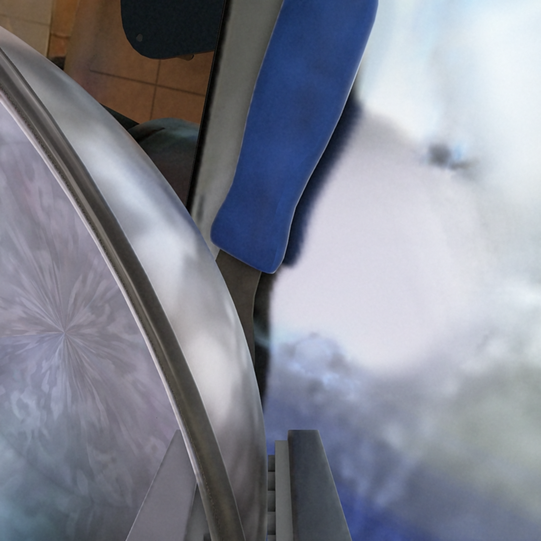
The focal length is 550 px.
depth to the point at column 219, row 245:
20.4 cm.
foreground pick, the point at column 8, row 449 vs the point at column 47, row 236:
The point at column 47, row 236.
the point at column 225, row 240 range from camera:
20.0 cm.
